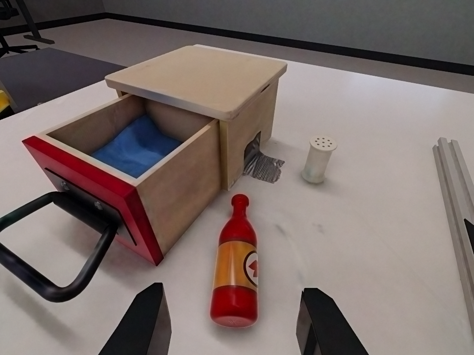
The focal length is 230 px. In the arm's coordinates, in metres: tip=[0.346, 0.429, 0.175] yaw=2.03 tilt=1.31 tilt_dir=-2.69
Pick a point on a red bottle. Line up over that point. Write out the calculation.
Red bottle: pixel (228, 305)
Spot straight below the gripper: (232, 353)
Gap right in the picture ≈ -0.003 m
Gap up in the picture ≈ 0.018 m
Picture right, in the arm's axes = (cos(yaw), sin(yaw)) = (cos(2.03), sin(2.03)) = (-0.443, 0.896)
Picture up, in the arm's axes = (-sin(yaw), cos(yaw)) = (-0.896, -0.443)
Move = gap right * picture right + gap up * picture up = -0.003 * (-0.443, 0.896) + 0.018 * (-0.896, -0.443) = (-0.015, -0.011) m
Goal = tip + move = (0.346, 0.429) + (-0.015, -0.011) = (0.331, 0.418) m
Length of the move = sqrt((-0.015)^2 + (-0.011)^2) = 0.019 m
Lined up to begin with (within 0.02 m)? 0.019 < 0.02, so yes
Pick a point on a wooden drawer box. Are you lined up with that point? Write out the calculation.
Wooden drawer box: pixel (166, 80)
Spot straight below the gripper: (232, 353)
Gap right in the picture ≈ -0.070 m
Gap up in the picture ≈ 0.203 m
Picture right, in the arm's axes = (cos(yaw), sin(yaw)) = (cos(2.03), sin(2.03)) = (-0.443, 0.896)
Picture up, in the arm's axes = (-sin(yaw), cos(yaw)) = (-0.896, -0.443)
Move = gap right * picture right + gap up * picture up = -0.070 * (-0.443, 0.896) + 0.203 * (-0.896, -0.443) = (-0.151, -0.153) m
Goal = tip + move = (0.346, 0.429) + (-0.151, -0.153) = (0.195, 0.276) m
Length of the move = sqrt((-0.151)^2 + (-0.153)^2) = 0.215 m
Lined up (within 0.02 m)? 0.215 >= 0.02, so no
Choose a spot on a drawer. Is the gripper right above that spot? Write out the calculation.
Drawer: pixel (82, 182)
Spot straight below the gripper: (232, 353)
Gap right in the picture ≈ -0.107 m
Gap up in the picture ≈ 0.083 m
Picture right, in the arm's axes = (cos(yaw), sin(yaw)) = (cos(2.03), sin(2.03)) = (-0.443, 0.896)
Picture up, in the arm's axes = (-sin(yaw), cos(yaw)) = (-0.896, -0.443)
Move = gap right * picture right + gap up * picture up = -0.107 * (-0.443, 0.896) + 0.083 * (-0.896, -0.443) = (-0.027, -0.133) m
Goal = tip + move = (0.346, 0.429) + (-0.027, -0.133) = (0.319, 0.296) m
Length of the move = sqrt((-0.027)^2 + (-0.133)^2) = 0.136 m
Lined up (within 0.02 m)? 0.136 >= 0.02, so no
